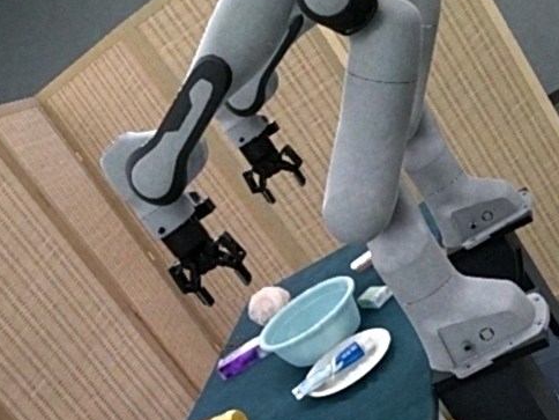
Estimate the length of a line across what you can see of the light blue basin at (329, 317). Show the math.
True span: about 21.1 cm
Edges: (276, 352), (352, 295)
Apparent span = sqrt((352 - 276)^2 + (352 - 295)^2) = 95 px
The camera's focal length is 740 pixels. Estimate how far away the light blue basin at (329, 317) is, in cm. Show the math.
Depth = focal length * true span / apparent span = 740 * 21.1 / 95 = 164.4 cm
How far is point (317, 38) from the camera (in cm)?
243.2
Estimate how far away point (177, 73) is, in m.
2.491
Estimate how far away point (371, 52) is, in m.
1.057
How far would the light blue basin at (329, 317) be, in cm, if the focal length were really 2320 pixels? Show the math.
Depth = focal length * true span / apparent span = 2320 * 21.1 / 95 = 515.3 cm
